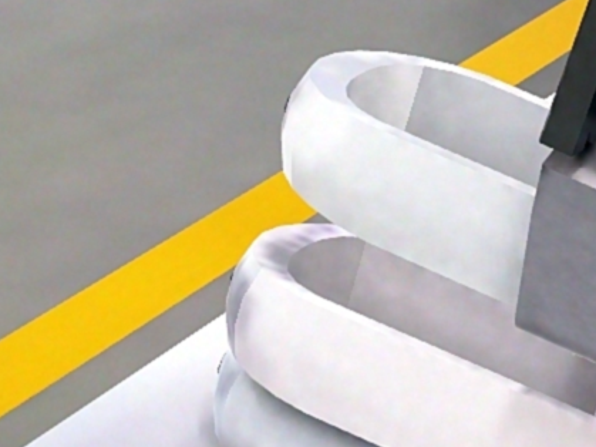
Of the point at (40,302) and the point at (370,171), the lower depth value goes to the point at (370,171).
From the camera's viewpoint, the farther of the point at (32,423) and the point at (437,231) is the point at (32,423).
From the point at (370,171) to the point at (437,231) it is 0.02 m.
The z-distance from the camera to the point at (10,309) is 2.61 m.
